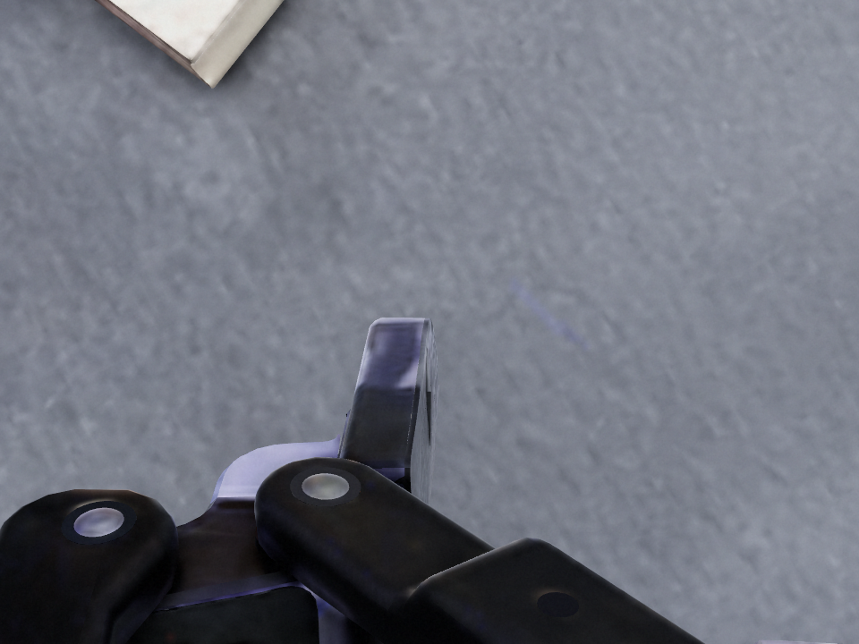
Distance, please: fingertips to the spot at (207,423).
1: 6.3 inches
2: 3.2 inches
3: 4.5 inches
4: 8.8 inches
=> 3
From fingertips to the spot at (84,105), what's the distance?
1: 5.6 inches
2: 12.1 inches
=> 1
